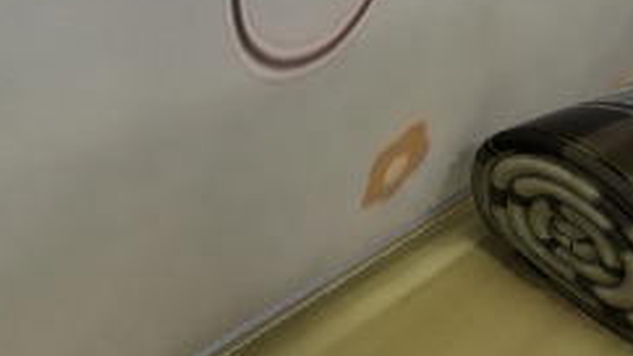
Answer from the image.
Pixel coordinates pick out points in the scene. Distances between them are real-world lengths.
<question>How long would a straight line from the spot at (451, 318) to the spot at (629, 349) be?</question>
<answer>Looks like 7.7 cm.</answer>
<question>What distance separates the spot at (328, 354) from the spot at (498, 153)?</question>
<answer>About 12.8 cm, straight-line.</answer>
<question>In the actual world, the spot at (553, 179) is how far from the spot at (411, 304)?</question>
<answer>About 8.3 cm.</answer>
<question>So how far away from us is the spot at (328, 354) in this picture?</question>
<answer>Approximately 37.2 cm.</answer>
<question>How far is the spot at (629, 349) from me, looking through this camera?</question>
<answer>Approximately 39.2 cm.</answer>
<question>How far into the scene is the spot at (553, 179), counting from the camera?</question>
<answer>It's roughly 40.0 cm from the lens.</answer>
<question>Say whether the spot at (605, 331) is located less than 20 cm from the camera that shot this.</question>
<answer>No.</answer>
